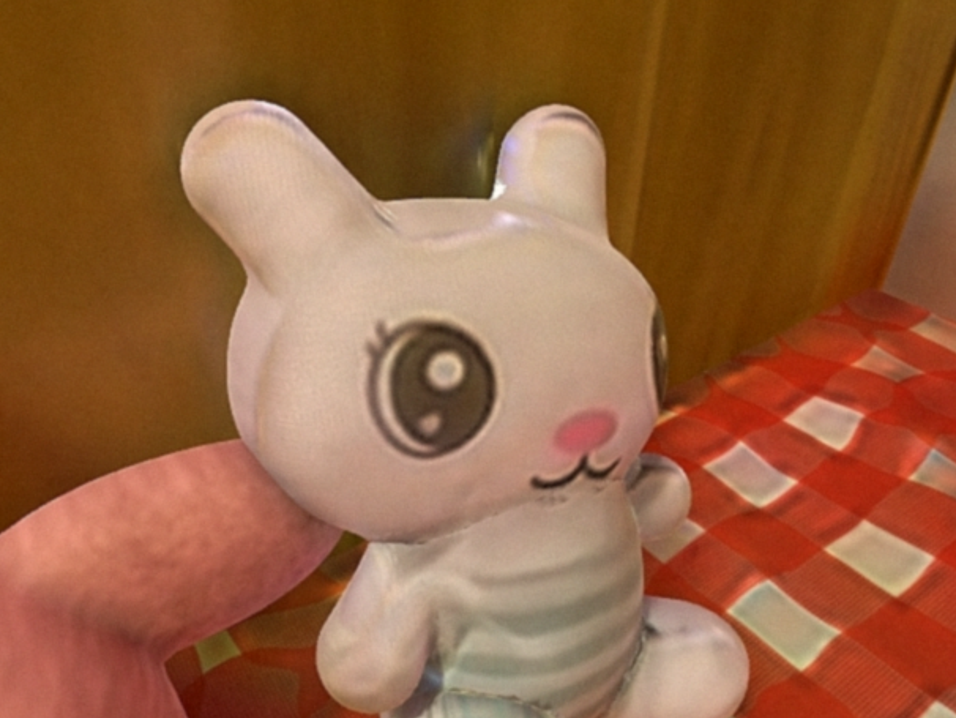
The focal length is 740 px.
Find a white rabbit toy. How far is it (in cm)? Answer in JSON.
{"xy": [407, 396], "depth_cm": 14.6}
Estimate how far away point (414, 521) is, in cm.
16.1
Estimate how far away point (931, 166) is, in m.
0.363
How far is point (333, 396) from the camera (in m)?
0.146
